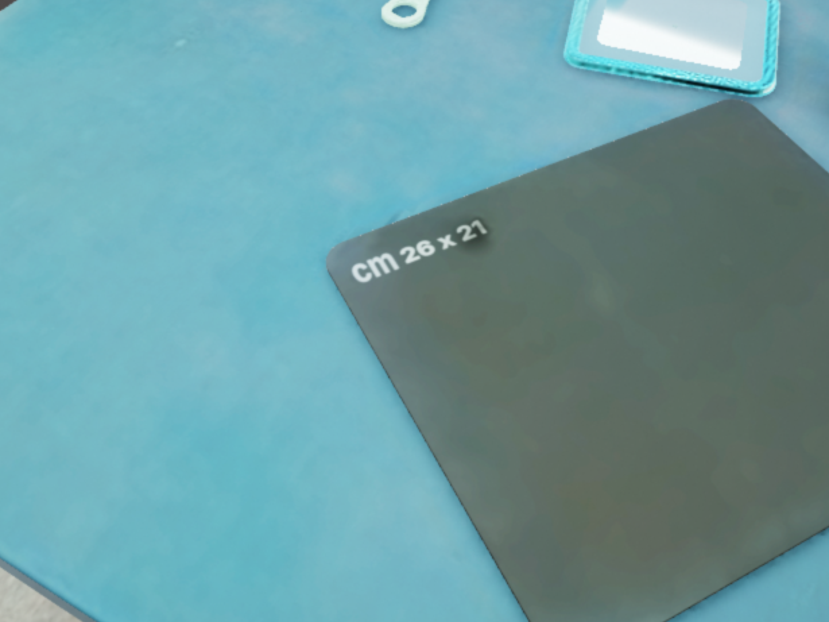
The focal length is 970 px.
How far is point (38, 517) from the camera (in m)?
0.451
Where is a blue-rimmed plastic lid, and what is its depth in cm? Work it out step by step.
Location: (615, 19)
Opposite edges: (572, 13), (777, 47)
Span in pixels = √((777 − 572)² + (47 − 13)²) = 208 px
Physical span ≈ 13.8 cm
Depth = focal length × physical span ÷ span in pixels = 970 × 13.8 ÷ 208 = 64.4 cm
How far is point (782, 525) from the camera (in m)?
0.436
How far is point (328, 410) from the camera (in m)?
0.484
